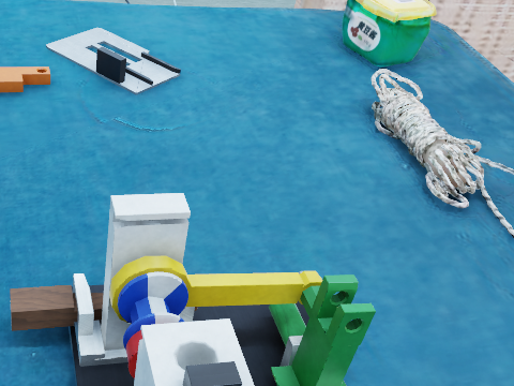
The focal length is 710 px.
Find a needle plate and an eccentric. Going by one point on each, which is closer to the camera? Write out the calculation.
Needle plate: pixel (150, 76), depth ≈ 74.8 cm
Eccentric: pixel (144, 294), depth ≈ 38.3 cm
Comparison: 38.3 < 74.8
Closer: eccentric
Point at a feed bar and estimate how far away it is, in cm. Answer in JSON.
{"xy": [34, 75], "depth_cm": 70.6}
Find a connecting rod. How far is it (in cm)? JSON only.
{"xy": [202, 294], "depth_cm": 39.8}
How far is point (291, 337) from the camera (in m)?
0.42
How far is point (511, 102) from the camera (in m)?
0.80
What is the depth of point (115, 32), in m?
0.84
